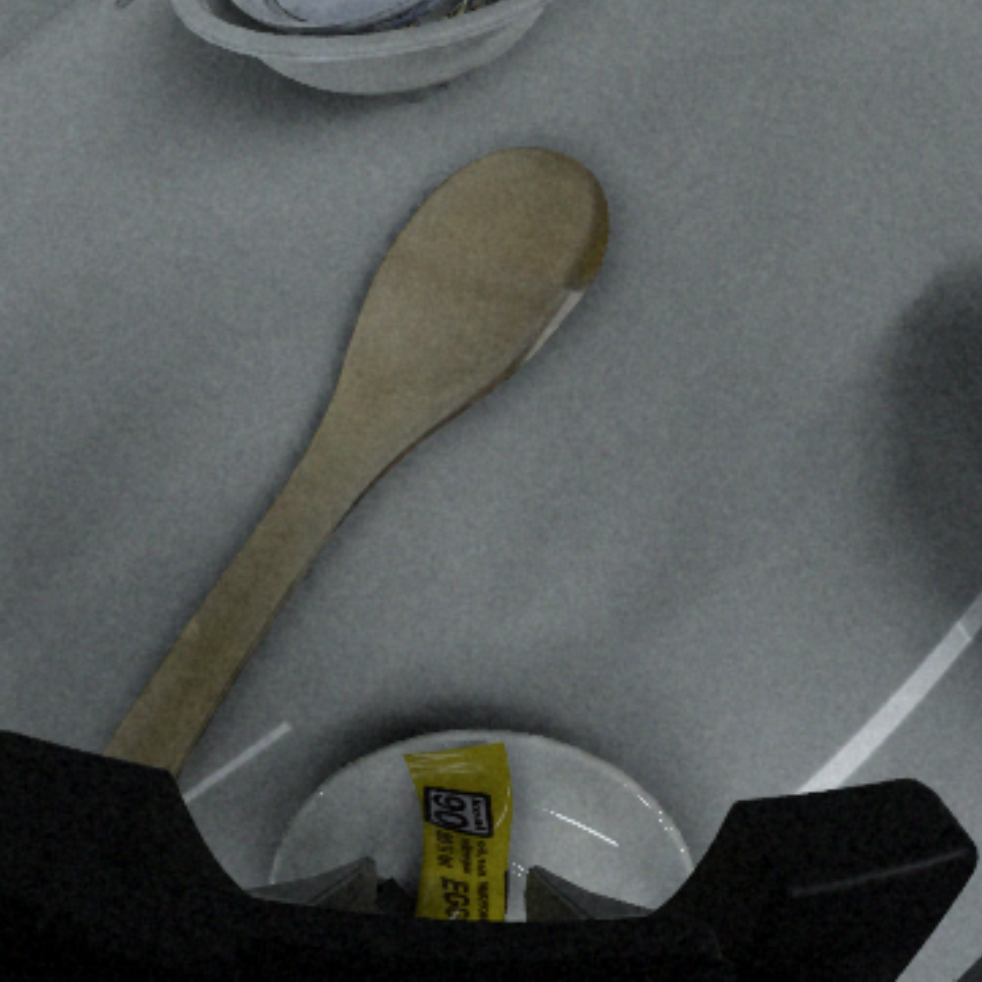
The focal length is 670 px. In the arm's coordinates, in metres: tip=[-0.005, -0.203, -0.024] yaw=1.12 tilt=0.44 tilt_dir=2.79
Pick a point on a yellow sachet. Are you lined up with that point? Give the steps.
Yellow sachet: at (467, 847)
Where the gripper would land: (456, 842)
Error right in the picture ≈ 0.003 m
Error up in the picture ≈ -0.001 m
Picture right, in the arm's axes = (cos(yaw), sin(yaw)) = (cos(1.12), sin(1.12)) = (0.436, 0.900)
Picture up, in the arm's axes = (-sin(yaw), cos(yaw)) = (-0.900, 0.436)
Move = error right · picture right + error up · picture up = 0.003 · (0.436, 0.900) + (-0.001) · (-0.900, 0.436) = (0.002, 0.002) m
Goal = tip + move = (-0.005, -0.203) + (0.002, 0.002) = (-0.003, -0.201) m
Distance to move = √(0.002² + 0.002²) = 0.003 m
Lined up (within 0.02 m)? 0.003 < 0.02, so yes
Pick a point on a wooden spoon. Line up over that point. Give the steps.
Wooden spoon: at (503, 210)
Where the gripper would land: (456, 842)
Error right in the picture ≈ 0.003 m
Error up in the picture ≈ 0.185 m
Picture right, in the arm's axes = (cos(yaw), sin(yaw)) = (cos(1.12), sin(1.12)) = (0.436, 0.900)
Picture up, in the arm's axes = (-sin(yaw), cos(yaw)) = (-0.900, 0.436)
Move = error right · picture right + error up · picture up = 0.003 · (0.436, 0.900) + 0.185 · (-0.900, 0.436) = (-0.165, 0.083) m
Goal = tip + move = (-0.005, -0.203) + (-0.165, 0.083) = (-0.170, -0.120) m
Distance to move = √((-0.165)² + 0.083²) = 0.185 m
Lined up already (within 0.02 m)? 0.185 ≥ 0.02, so no
